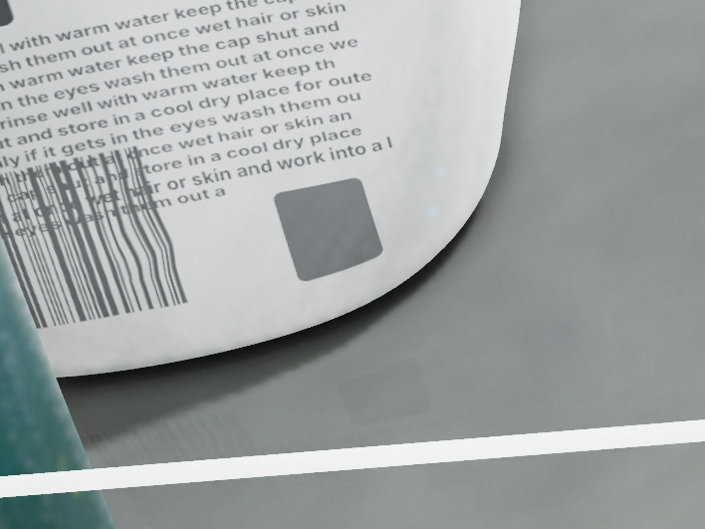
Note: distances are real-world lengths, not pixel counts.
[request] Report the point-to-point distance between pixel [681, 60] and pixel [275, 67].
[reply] 0.064 m.
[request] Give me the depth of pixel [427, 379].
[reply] 0.462 m.
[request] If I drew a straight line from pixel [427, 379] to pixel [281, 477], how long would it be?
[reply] 0.020 m.
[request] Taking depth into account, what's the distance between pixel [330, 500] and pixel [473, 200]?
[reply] 0.039 m.
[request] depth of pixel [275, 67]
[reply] 0.438 m.
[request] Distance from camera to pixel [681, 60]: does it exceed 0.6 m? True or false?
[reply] False.
